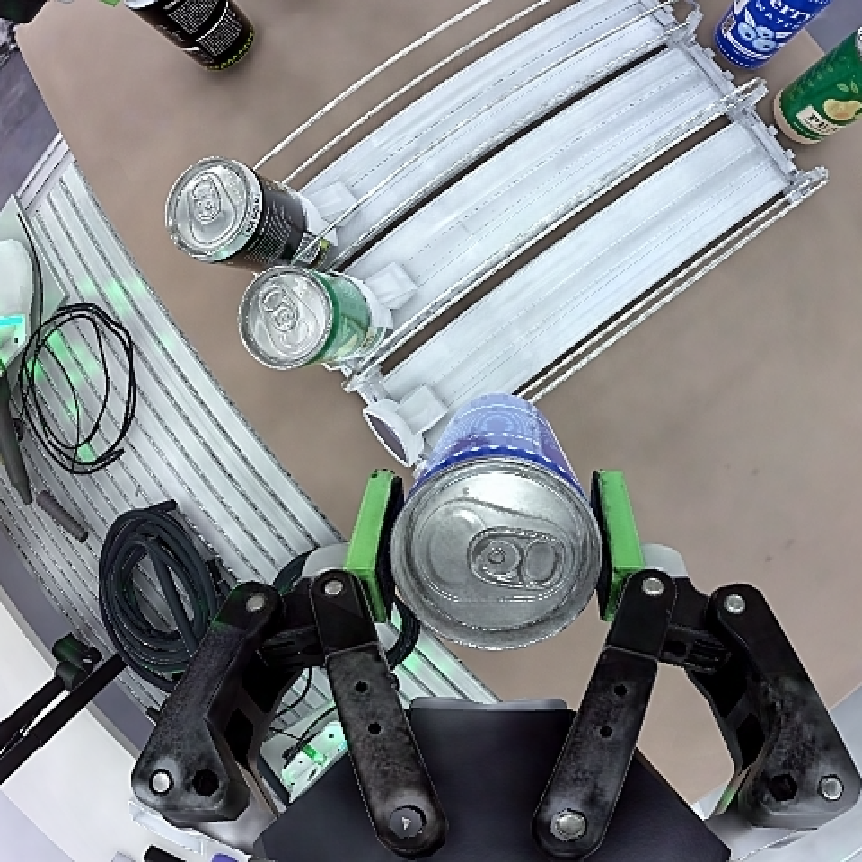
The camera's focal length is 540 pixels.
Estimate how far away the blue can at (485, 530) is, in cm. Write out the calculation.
Physical size ≈ 5.1 cm
Edges: (393, 577), (579, 484)
Size in pixels = √((579 − 393)² + (577 − 484)²) = 208 px
Distance = focal length × physical size / size in pixels = 540 × 5.1 / 208 = 13.2 cm
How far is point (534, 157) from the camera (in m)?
0.35
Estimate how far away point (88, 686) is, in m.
0.48
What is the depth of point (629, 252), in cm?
36.6
